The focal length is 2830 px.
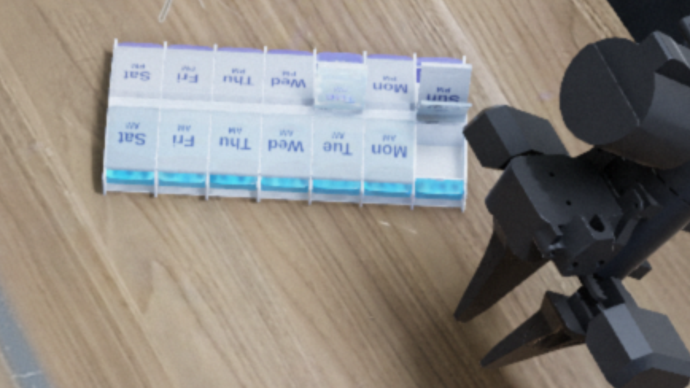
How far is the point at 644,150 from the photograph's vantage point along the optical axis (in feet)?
4.753

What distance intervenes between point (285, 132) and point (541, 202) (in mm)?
319

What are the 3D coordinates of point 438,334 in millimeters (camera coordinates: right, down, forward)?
(56, 85, 1716)

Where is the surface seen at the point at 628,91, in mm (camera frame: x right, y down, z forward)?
(144, -52, 1435)

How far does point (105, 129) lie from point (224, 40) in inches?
4.14

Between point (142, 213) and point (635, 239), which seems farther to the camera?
point (142, 213)

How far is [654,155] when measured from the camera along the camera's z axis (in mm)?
1457

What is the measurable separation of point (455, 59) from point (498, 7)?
6.7 cm

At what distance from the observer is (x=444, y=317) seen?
172.3 centimetres

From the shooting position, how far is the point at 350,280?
1735 mm

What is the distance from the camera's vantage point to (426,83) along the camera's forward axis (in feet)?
5.758

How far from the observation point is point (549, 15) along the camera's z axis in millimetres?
1864

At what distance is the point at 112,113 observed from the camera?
1.764 meters

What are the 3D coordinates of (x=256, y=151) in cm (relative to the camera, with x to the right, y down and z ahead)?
(-5.5, -2.6, 175.7)

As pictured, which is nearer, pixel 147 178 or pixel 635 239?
pixel 635 239

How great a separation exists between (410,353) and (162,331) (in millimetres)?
150

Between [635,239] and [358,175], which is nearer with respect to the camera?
[635,239]

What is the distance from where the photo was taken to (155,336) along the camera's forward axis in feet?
5.591

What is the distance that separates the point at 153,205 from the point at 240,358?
4.86 inches

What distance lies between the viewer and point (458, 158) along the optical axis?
179.1cm

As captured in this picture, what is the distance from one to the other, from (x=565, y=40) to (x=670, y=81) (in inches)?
16.43
